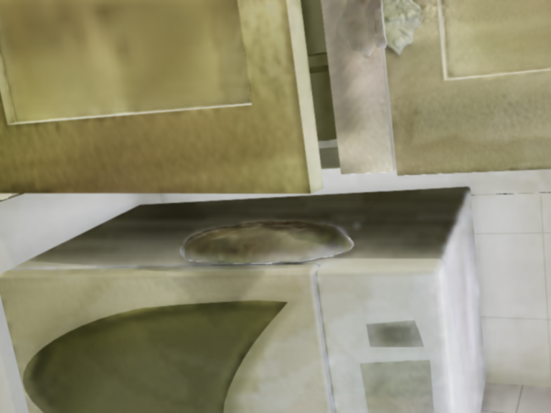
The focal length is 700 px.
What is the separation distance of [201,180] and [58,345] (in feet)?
0.891

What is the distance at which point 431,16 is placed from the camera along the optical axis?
504 mm

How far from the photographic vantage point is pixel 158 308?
2.192 feet

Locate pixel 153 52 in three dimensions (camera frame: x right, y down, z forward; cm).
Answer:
(-10.1, -12.8, 58.3)

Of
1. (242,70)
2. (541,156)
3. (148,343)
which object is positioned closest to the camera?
(541,156)

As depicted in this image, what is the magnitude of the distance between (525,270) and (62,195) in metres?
0.571

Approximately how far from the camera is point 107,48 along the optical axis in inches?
23.99

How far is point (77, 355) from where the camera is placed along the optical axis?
28.27 inches

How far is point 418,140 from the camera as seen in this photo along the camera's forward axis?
531mm

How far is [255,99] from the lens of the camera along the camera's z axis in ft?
1.736

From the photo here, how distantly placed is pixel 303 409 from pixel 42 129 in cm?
35.9

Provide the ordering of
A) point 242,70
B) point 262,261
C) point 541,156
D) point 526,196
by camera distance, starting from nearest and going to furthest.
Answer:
point 541,156, point 242,70, point 262,261, point 526,196

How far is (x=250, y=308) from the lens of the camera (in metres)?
0.633

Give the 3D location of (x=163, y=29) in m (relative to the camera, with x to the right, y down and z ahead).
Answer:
(-0.091, -0.144, 0.571)

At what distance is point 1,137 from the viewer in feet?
2.314

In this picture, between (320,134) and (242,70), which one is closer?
(242,70)

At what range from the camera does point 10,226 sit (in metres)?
0.790

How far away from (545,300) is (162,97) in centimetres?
53.3

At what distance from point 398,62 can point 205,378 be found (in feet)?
1.142

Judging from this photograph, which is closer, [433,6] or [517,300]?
[433,6]

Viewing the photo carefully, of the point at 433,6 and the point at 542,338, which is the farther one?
the point at 542,338

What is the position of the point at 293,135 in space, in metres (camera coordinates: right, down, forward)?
(0.014, -0.053, 0.519)

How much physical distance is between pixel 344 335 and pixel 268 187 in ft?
0.511
